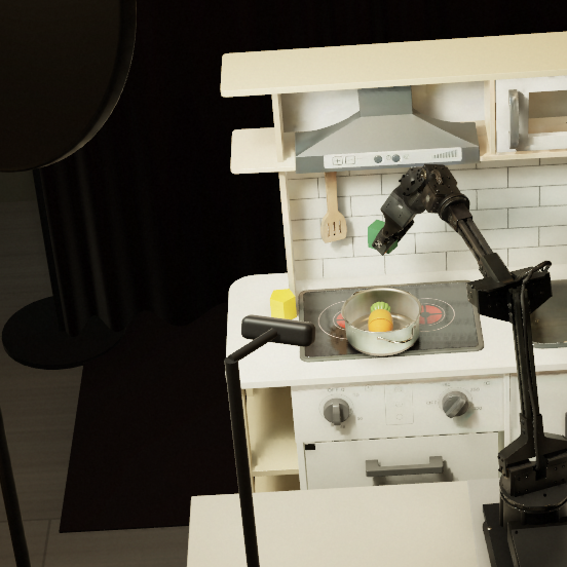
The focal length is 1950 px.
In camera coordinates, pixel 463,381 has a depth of ten feet.
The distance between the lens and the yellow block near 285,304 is ten feet.
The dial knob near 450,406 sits ten feet from the camera.
